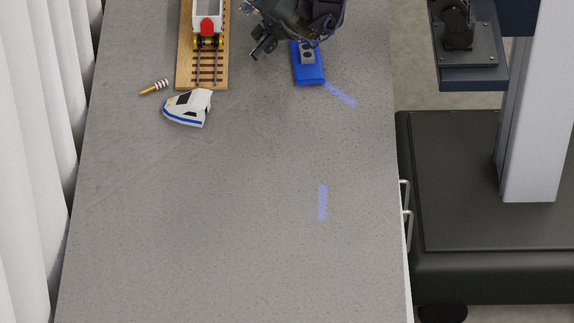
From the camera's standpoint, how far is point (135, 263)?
236.1 cm

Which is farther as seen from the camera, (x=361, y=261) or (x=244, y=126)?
(x=244, y=126)

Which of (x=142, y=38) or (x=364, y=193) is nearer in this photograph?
(x=364, y=193)

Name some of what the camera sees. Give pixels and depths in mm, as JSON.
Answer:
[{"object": "train nose", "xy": [186, 102], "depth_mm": 2571}, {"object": "bogie", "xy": [199, 40], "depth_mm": 2710}]

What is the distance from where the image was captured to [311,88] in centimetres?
266.7

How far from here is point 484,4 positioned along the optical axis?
8.733ft

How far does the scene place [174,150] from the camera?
2.551m

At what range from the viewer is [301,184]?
249.1cm

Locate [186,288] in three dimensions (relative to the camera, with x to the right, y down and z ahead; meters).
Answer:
(-0.179, 0.226, 2.323)

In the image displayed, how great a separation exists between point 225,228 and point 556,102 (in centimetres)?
91.4

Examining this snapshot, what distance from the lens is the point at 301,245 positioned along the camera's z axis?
239.0 centimetres

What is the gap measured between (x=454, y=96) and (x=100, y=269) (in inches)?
67.07

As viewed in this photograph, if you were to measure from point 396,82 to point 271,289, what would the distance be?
1616mm

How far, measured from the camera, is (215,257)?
7.779 feet

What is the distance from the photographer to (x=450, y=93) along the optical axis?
3801 mm

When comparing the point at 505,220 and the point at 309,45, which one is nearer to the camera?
the point at 309,45

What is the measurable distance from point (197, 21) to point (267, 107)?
238mm

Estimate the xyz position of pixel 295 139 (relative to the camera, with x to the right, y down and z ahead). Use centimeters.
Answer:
(1.7, -4.2, 257.0)
